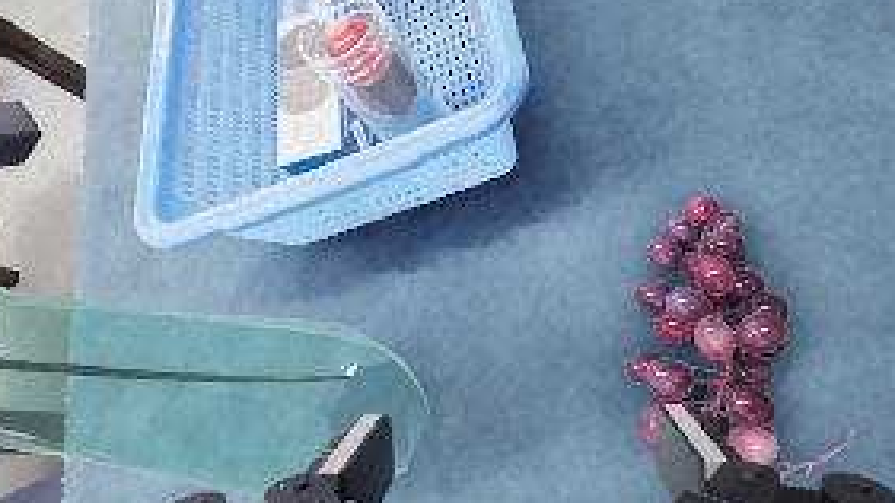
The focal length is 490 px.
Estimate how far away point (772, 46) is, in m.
0.323
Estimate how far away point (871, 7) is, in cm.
31.1
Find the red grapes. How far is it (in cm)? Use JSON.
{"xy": [759, 304], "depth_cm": 25.0}
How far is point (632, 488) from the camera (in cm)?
26.8
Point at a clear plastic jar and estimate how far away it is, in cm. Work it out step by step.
Position in the image: (358, 74)
Endpoints: (338, 92), (405, 45)
Size in the image = sqrt((405 - 338)^2 + (92 - 45)^2) = 82 px
Real size ≈ 4.9 cm
Depth = focal length * real size / size in the image = 490 * 4.9 / 82 = 29.3 cm
